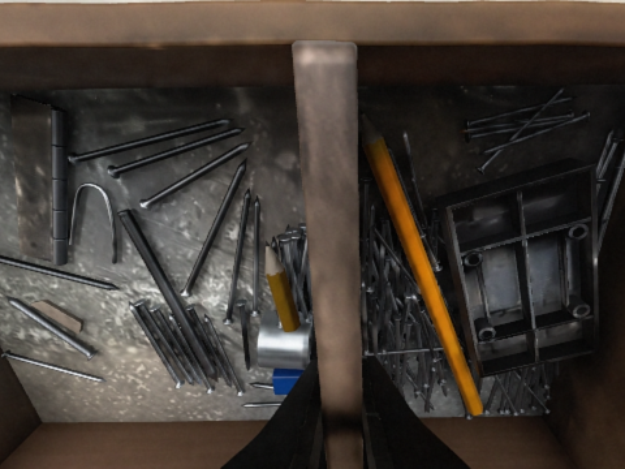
distance from camera to the small hinge at [39, 190] (inches)? No need to be exact. Use a full sentence.
=> Seen from the camera, the small hinge at [39, 190] lies at a depth of 5 in.
What's the depth of the long nail at [199, 172] in this frame (inches)? No need to be exact. Use a full sentence.
=> Relative to the camera, the long nail at [199, 172] sits at a depth of 5 in.
Let me check the distance from the small brown wood chip at [44, 304] to the long nail at [199, 172]. (in inches) No need to be exact. Use a full sentence.
=> In the real scene, the small brown wood chip at [44, 304] and the long nail at [199, 172] are separated by 4 in, point to point.
If you measured from the camera, would the small brown wood chip at [44, 304] or point [201, 97] be closer? Use a full sentence.
=> Looking at the small brown wood chip at [44, 304] and point [201, 97], the camera sits closer to point [201, 97].
What is the distance between point [201, 97] and the small hinge at [39, 190], measured point to point (inches)? No need to be exact. Use a full sentence.
=> The distance from point [201, 97] to the small hinge at [39, 190] is 3 in.
Which is the closer of the two, point [30, 99] or point [151, 467]? Use a full sentence.
=> Of the two, point [30, 99] and point [151, 467], the one nearest the camera is point [30, 99].
Find the depth of point [129, 339]. (in inches) No need to be exact. Use a full sentence.
=> Seen from the camera, point [129, 339] lies at a depth of 6 in.
